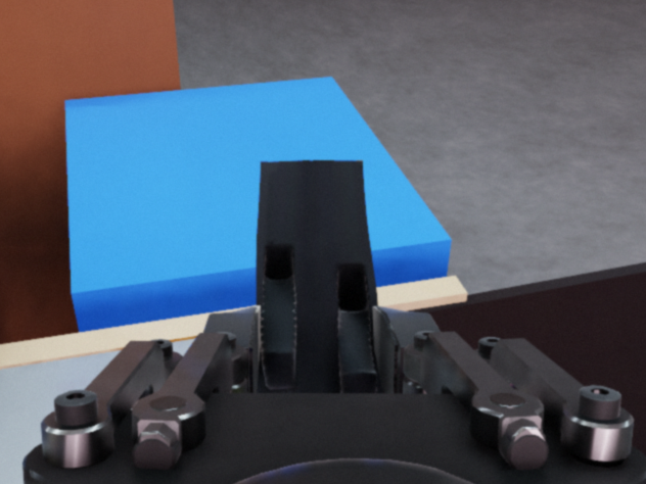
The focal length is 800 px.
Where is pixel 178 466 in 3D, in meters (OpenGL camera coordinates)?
(-0.021, -0.032, -0.113)

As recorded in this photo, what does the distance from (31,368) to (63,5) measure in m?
0.706

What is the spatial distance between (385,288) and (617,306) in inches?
11.35

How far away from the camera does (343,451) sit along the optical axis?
0.119 meters

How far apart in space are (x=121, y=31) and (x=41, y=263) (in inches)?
18.41

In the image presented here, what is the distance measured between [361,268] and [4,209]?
4.263 ft

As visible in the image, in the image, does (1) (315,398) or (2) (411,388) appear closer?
(1) (315,398)

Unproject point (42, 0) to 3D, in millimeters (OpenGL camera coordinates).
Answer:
(-430, 370, -1230)

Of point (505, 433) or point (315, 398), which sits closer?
point (505, 433)

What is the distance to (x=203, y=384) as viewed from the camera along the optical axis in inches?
5.18

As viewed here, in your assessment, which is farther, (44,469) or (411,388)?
(411,388)

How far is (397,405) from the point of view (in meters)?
0.136

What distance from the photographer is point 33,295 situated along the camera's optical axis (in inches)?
59.34

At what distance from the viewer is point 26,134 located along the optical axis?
1.335 metres

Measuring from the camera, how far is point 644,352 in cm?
99.4

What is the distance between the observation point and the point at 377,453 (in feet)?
0.388

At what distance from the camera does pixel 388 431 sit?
126mm

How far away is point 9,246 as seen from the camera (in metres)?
1.438

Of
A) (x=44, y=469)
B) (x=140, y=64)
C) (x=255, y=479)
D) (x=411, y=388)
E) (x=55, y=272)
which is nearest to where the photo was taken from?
(x=255, y=479)

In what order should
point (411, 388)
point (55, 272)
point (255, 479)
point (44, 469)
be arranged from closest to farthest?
point (255, 479), point (44, 469), point (411, 388), point (55, 272)

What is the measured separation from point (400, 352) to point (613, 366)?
0.896 metres

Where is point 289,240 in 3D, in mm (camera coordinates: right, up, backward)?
(-10, 0, -231)

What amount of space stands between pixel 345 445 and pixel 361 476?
0.117 feet
